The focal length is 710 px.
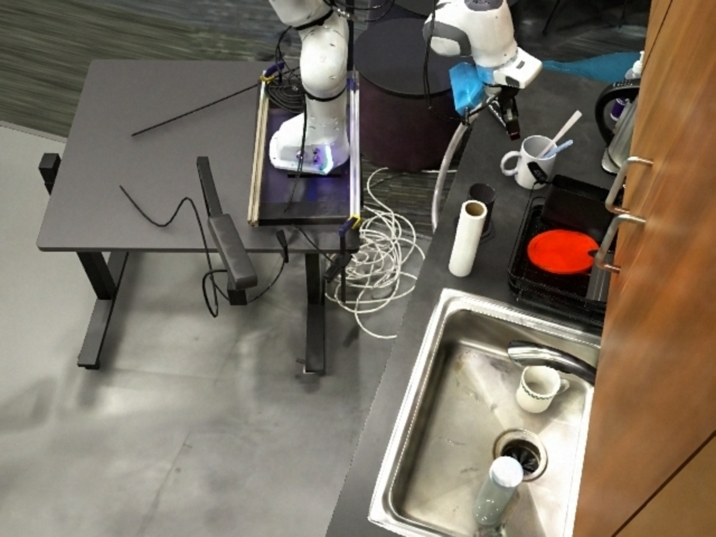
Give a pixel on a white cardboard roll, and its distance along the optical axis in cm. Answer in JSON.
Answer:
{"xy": [469, 235], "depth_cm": 151.2}

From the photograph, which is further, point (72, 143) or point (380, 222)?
point (380, 222)

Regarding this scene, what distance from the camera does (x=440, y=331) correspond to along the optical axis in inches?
60.53

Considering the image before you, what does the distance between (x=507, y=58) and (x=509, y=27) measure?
0.06 meters

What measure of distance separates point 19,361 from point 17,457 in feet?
1.16

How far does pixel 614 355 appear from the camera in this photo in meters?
0.82

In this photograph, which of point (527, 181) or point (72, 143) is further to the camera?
point (72, 143)

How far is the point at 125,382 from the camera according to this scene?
7.913ft

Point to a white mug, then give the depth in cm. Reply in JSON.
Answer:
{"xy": [534, 389], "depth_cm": 158.3}

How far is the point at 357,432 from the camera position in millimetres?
2319

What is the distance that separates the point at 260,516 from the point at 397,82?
1.66 m

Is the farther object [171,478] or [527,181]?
[171,478]

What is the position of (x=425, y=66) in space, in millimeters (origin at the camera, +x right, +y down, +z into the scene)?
(127, -379, 1335)

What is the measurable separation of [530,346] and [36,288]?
2022 mm

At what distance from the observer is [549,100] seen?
2.02 meters

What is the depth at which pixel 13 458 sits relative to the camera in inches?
88.22

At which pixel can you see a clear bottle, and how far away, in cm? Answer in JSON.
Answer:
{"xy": [484, 505], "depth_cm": 133.4}

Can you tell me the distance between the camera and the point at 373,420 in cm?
141.0

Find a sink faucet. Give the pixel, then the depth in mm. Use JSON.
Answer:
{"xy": [519, 357], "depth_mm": 1292}

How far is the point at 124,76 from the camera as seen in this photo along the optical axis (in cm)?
223.4

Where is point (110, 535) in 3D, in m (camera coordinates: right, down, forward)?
(-0.732, 0.788, 2.104)
